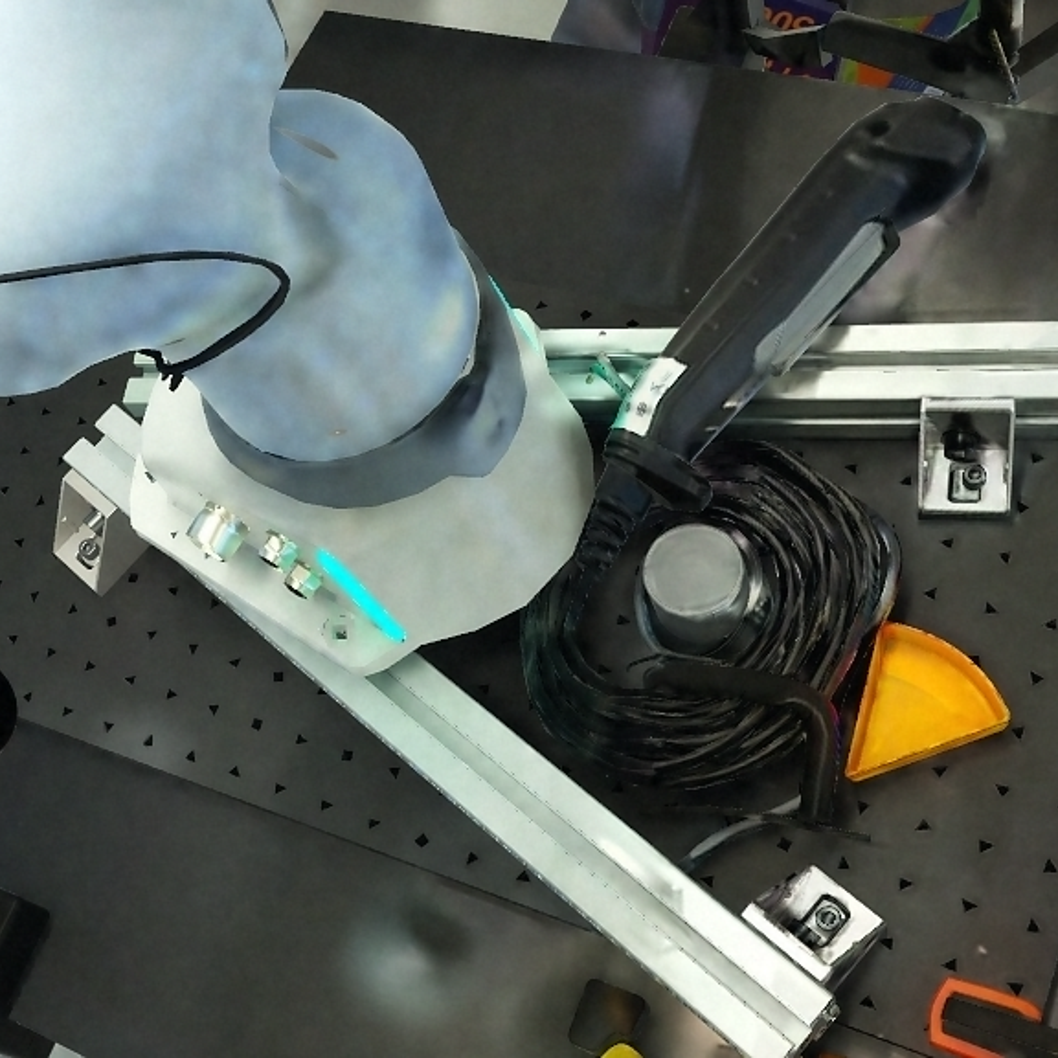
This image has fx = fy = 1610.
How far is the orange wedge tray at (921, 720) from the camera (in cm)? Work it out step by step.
True size ~ 5.6 cm
Edge pixels: (861, 698), (998, 731)
Size in pixels = sqrt((998 - 861)**2 + (731 - 698)**2) = 141 px
Depth = focal length * true size / size in pixels = 1610 * 5.6 / 141 = 63.9 cm
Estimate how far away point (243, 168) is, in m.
0.438
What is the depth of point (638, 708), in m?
0.689
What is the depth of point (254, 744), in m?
0.775
